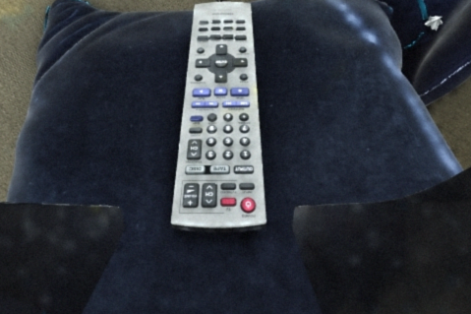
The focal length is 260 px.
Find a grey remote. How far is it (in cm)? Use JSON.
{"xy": [220, 195], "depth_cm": 14.2}
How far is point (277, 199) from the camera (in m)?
0.154
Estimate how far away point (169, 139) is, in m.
0.178
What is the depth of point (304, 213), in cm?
9.8
